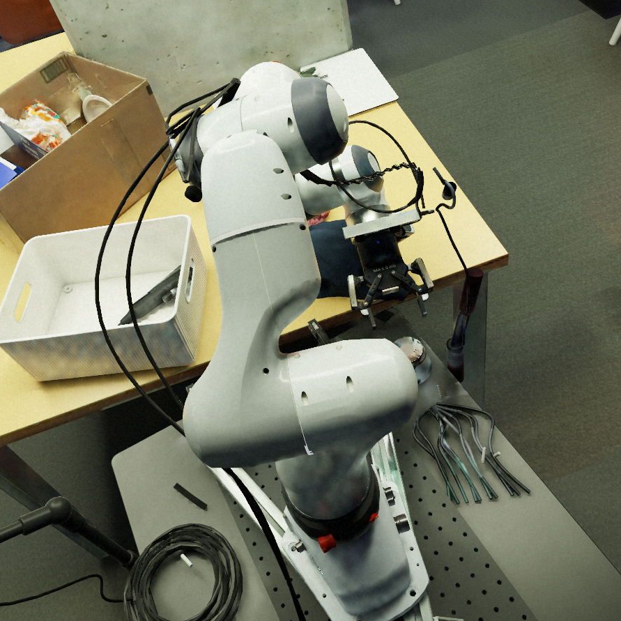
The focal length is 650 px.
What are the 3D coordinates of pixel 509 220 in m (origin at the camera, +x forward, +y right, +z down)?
(2.375, 0.728, -0.330)

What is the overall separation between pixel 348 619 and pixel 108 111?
118.2 centimetres

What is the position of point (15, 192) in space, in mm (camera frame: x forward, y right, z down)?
(1388, -647, -258)

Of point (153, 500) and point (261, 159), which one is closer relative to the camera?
point (261, 159)

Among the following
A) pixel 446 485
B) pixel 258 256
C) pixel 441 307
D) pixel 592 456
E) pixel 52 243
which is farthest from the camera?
pixel 441 307

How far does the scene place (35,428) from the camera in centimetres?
131.7

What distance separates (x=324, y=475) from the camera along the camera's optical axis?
75.2 centimetres

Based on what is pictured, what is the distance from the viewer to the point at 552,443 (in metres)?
1.852

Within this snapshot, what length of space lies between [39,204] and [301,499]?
3.303 ft

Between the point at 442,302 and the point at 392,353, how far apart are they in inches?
62.02

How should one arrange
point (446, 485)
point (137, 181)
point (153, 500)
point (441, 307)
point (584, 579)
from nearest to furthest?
point (137, 181) < point (584, 579) < point (446, 485) < point (153, 500) < point (441, 307)

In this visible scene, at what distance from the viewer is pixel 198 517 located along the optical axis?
1.082 meters

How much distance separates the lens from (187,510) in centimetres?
109.3

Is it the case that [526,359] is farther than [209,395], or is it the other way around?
[526,359]

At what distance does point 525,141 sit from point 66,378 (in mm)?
2045

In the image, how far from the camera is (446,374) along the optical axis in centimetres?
116.0

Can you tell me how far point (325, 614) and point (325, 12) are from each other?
1532 millimetres

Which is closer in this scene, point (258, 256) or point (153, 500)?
point (258, 256)

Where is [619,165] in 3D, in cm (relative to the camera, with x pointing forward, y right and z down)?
(244.0, 116.2, -54.6)

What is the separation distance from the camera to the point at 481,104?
9.219 feet

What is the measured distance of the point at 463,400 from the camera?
1123 millimetres

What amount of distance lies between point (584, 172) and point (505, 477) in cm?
178.0

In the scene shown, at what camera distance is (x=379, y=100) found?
1731 millimetres
